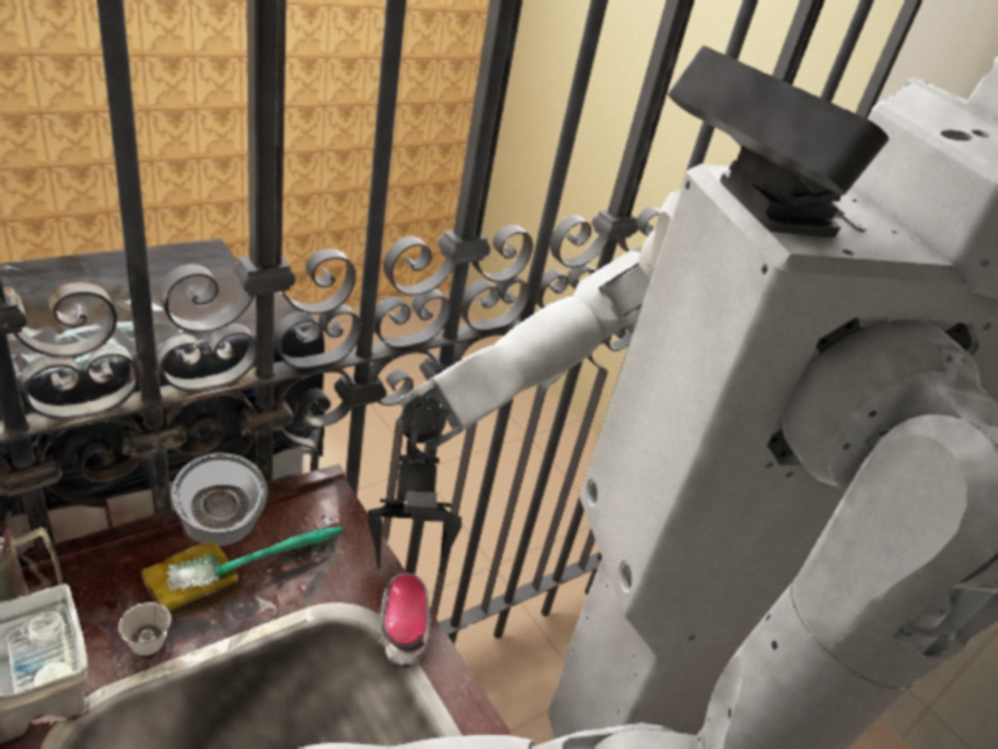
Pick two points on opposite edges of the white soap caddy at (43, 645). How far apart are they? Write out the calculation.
Real span: about 14.7 cm
Edges: (43, 588), (43, 716)
Span in pixels = 716 - 588 = 128 px
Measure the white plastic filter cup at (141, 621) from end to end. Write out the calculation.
Real span: about 6.3 cm
Edges: (129, 609), (163, 643)
Span in pixels = sqrt((163 - 129)^2 + (643 - 609)^2) = 48 px
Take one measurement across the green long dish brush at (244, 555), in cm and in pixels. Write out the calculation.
Real span: about 24.4 cm
Edges: (166, 582), (331, 527)
Span in pixels = sqrt((331 - 166)^2 + (582 - 527)^2) = 174 px
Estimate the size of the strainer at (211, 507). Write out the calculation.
Real span: about 8.1 cm
Edges: (190, 507), (249, 507)
Span in pixels = 249 - 190 = 59 px
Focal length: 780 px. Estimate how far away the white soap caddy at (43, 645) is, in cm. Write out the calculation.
Distance from the camera = focal length * real span / span in pixels = 780 * 14.7 / 128 = 89.6 cm
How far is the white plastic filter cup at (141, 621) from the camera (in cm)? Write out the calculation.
Distance from the camera = focal length * real span / span in pixels = 780 * 6.3 / 48 = 102.4 cm
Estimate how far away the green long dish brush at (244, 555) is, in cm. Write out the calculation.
Distance from the camera = focal length * real span / span in pixels = 780 * 24.4 / 174 = 109.4 cm
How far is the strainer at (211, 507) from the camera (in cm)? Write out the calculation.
Distance from the camera = focal length * real span / span in pixels = 780 * 8.1 / 59 = 107.1 cm
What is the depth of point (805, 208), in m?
0.61
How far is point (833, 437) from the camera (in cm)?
61.6
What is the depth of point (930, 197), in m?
0.63
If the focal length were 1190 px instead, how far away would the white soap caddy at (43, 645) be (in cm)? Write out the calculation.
Distance from the camera = focal length * real span / span in pixels = 1190 * 14.7 / 128 = 136.7 cm
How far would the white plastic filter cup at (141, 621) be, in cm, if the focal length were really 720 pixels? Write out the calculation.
Distance from the camera = focal length * real span / span in pixels = 720 * 6.3 / 48 = 94.5 cm
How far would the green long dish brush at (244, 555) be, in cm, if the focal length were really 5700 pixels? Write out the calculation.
Distance from the camera = focal length * real span / span in pixels = 5700 * 24.4 / 174 = 799.3 cm
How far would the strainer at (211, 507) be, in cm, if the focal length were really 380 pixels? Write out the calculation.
Distance from the camera = focal length * real span / span in pixels = 380 * 8.1 / 59 = 52.2 cm
